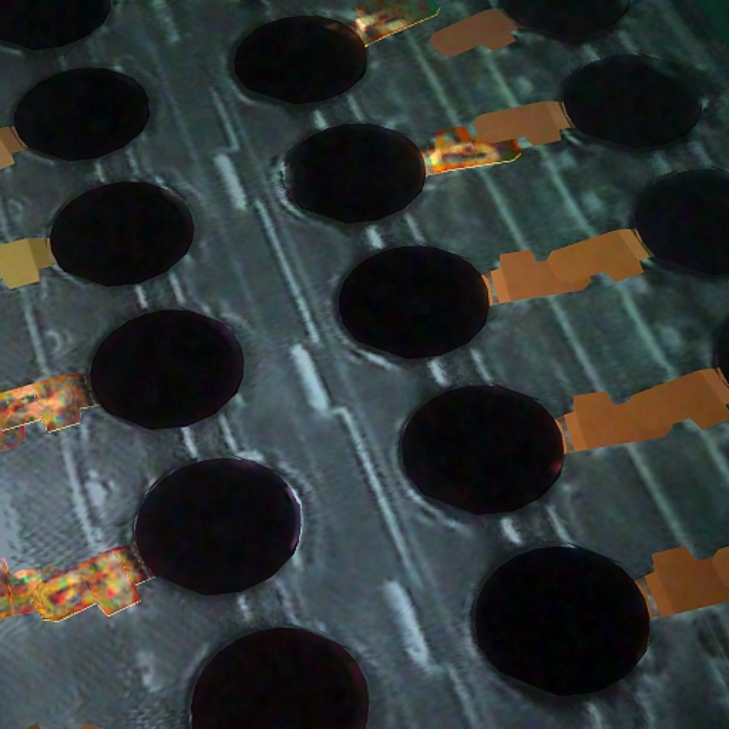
distance camera pixel x=664, y=211
No need to be exact. Tell me briefly. Looking through the camera, pixel x=664, y=211 is about 20 in away.
Who's farther from the camera here, pixel x=234, y=708 or pixel x=467, y=157? Answer in a sentence. Of pixel x=234, y=708 and pixel x=467, y=157, the camera is farther from pixel x=467, y=157.
Calculate the distance from pixel x=548, y=474 to pixel x=46, y=19. No need to be exact. Tell me briefly. As the crow flies, pixel x=548, y=474 to pixel x=46, y=19 is 9 in.
In this picture, how far from the camera is pixel x=632, y=652? No need to be exact. Tell me briefly. The image puts pixel x=632, y=652 at a depth of 17 in.
